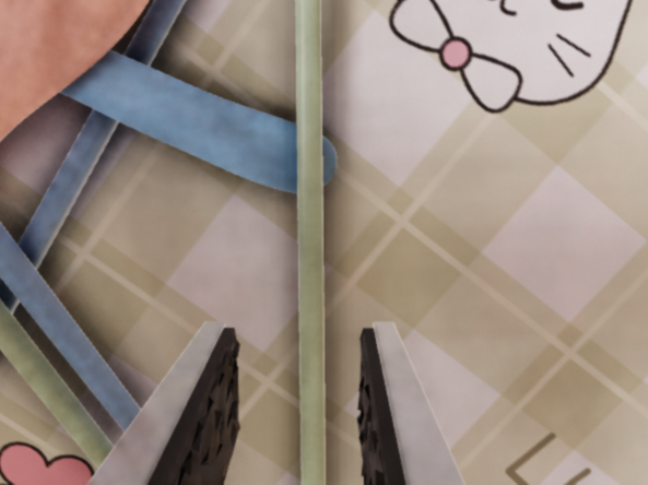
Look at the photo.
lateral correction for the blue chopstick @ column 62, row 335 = left
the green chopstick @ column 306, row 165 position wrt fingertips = right: 0 centimetres, up: 4 centimetres, forward: 3 centimetres
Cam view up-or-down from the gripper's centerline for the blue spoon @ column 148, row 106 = up
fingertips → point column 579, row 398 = 10 centimetres
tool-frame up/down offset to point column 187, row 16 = up: 8 centimetres
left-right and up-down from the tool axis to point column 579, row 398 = right: 8 centimetres, down: 3 centimetres
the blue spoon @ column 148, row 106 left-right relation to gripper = left
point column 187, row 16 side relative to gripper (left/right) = left
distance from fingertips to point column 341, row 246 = 5 centimetres
